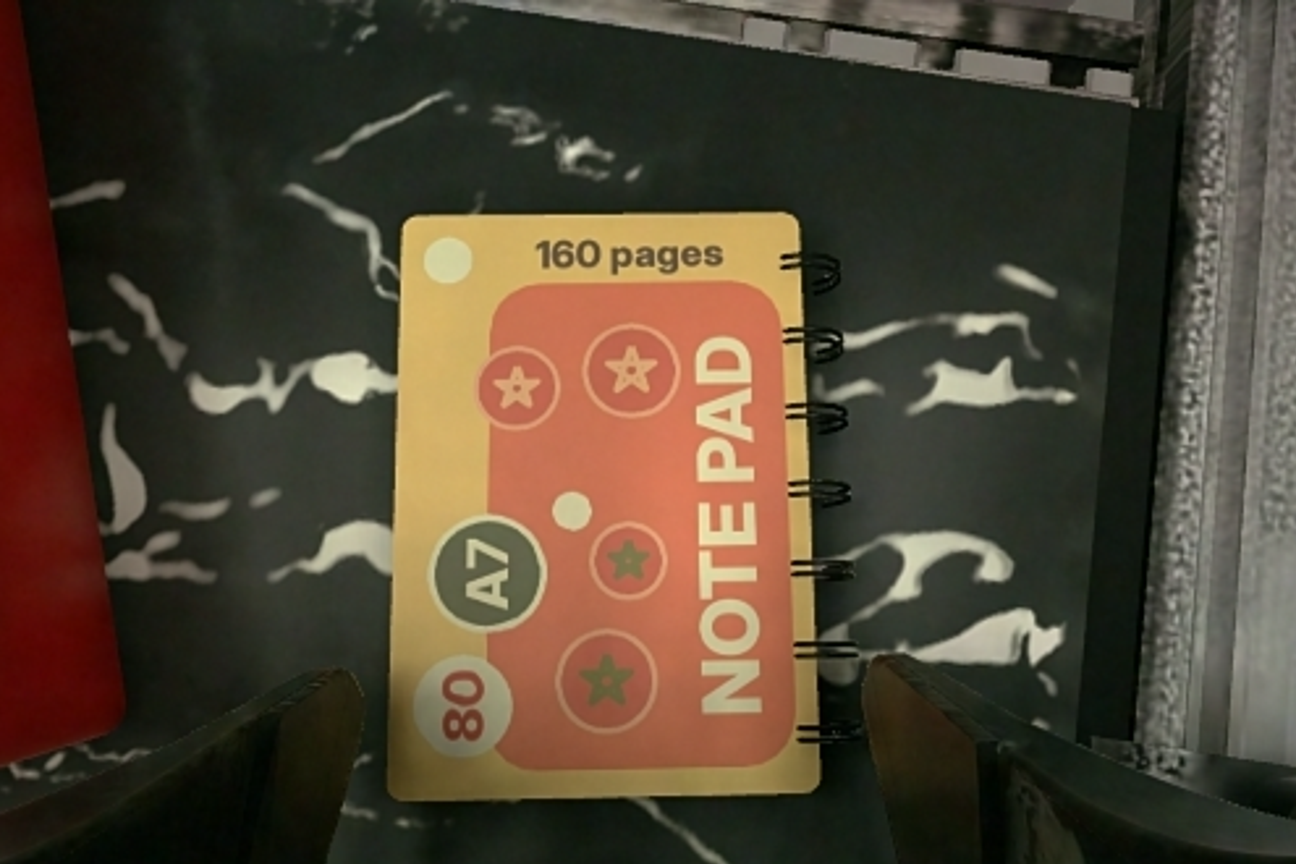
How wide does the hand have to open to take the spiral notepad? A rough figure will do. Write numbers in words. eight centimetres
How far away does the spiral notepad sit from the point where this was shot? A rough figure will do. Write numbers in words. sixteen centimetres
